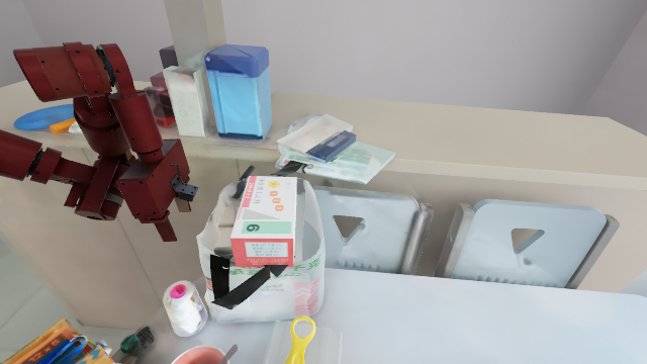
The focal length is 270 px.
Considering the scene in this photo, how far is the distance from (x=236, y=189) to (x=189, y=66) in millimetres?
351

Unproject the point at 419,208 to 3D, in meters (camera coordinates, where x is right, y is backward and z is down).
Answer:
(0.218, -0.619, 0.061)

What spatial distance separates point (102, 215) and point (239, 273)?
309 millimetres

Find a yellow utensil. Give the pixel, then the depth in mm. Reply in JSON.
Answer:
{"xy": [299, 336], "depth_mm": 511}

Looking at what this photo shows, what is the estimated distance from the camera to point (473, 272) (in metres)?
0.723

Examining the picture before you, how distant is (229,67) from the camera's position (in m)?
0.567

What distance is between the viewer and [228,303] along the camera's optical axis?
0.426 meters

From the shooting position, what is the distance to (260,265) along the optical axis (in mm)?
405

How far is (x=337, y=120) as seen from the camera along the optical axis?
75.5 centimetres

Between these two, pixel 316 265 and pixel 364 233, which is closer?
pixel 316 265

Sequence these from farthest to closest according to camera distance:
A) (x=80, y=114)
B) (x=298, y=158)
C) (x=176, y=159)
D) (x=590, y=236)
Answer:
1. (x=590, y=236)
2. (x=298, y=158)
3. (x=176, y=159)
4. (x=80, y=114)

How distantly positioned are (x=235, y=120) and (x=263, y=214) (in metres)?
0.322

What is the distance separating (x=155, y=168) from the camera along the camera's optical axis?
423mm

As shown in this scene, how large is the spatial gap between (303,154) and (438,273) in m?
0.481

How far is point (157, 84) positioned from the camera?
0.708 meters

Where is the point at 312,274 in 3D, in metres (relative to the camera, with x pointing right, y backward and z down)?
(-0.019, -0.481, 0.164)

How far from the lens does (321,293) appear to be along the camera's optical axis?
1.903 feet

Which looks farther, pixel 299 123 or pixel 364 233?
pixel 299 123

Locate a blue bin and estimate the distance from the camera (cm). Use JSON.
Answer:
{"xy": [251, 77], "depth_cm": 57.7}
